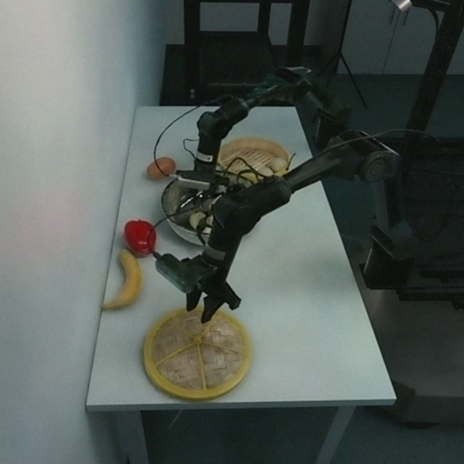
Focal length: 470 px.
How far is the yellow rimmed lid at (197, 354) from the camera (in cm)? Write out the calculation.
Actual size ≈ 21.9 cm
Endpoints: (143, 354), (251, 354)
Size in the image = 251 - 143 = 108 px
Depth = focal length × actual size / size in the image = 470 × 21.9 / 108 = 95.3 cm
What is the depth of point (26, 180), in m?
0.593
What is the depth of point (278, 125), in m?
1.683
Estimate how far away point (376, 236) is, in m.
1.050
